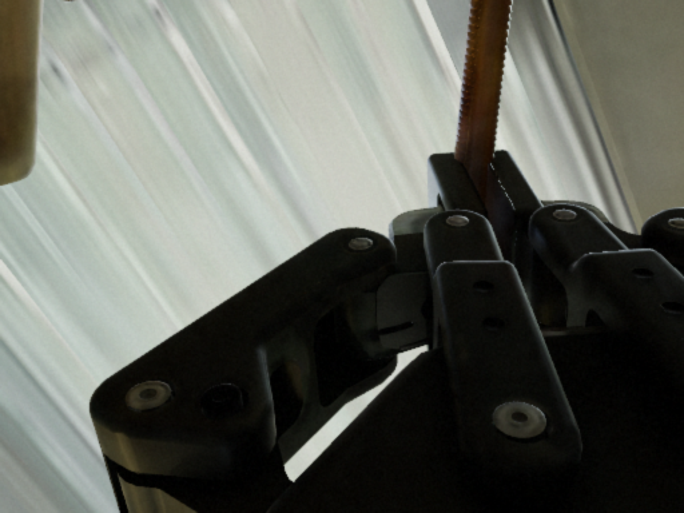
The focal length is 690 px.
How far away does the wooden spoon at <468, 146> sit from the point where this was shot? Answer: Around 152 mm.
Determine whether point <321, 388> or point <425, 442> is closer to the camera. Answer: Point <425, 442>.
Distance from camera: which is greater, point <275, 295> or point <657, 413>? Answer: Point <275, 295>.
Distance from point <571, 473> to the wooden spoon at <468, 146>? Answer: Around 95 mm.
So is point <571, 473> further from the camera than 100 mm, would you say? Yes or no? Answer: No.
